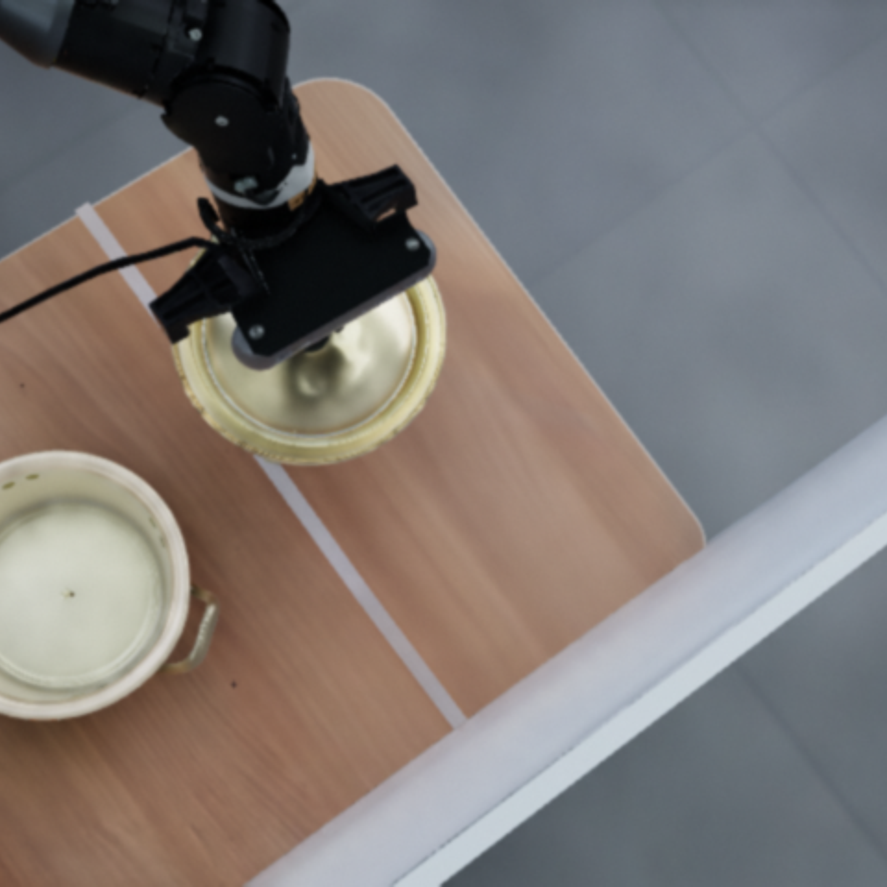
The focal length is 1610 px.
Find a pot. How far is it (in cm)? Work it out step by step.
Pixel: (54, 636)
Opposite edges: (85, 453), (85, 712)
Size in the image = 712 - 453 = 259 px
Real size ~ 16.2 cm
Distance from the camera = focal length * real size / size in the image = 1610 * 16.2 / 259 = 100.7 cm
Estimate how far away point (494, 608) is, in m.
1.106
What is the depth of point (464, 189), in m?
1.953
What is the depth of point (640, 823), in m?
1.827
